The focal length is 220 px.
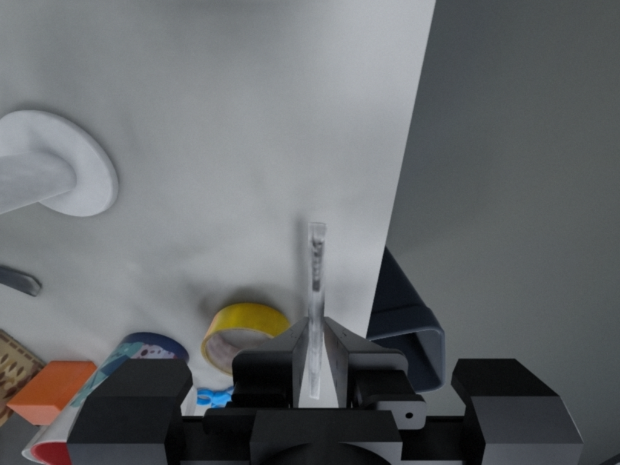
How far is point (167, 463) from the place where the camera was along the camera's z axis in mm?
76

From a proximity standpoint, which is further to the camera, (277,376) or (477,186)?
(477,186)

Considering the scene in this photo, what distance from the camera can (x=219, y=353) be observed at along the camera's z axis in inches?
9.48

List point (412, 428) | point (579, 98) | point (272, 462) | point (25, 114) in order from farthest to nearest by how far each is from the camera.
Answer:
point (579, 98)
point (25, 114)
point (412, 428)
point (272, 462)

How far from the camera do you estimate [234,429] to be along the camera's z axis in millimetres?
89

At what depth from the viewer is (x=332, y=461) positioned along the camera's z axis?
0.064 m

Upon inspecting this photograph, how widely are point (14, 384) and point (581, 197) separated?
1.857m

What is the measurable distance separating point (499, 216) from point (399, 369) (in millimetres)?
1353

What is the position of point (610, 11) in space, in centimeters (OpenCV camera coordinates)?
(100.4, -73.9, 72.8)

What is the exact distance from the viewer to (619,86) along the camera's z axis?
0.830m

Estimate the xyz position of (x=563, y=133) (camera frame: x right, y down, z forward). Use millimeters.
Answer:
(1061, -413, 910)

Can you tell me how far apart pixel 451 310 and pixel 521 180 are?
86.1 cm

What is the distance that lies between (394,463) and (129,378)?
103 mm

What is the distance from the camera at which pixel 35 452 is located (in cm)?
17.8

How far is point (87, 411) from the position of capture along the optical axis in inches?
3.09

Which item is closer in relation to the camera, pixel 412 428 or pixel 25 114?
pixel 412 428

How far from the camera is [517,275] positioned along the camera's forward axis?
1.282m
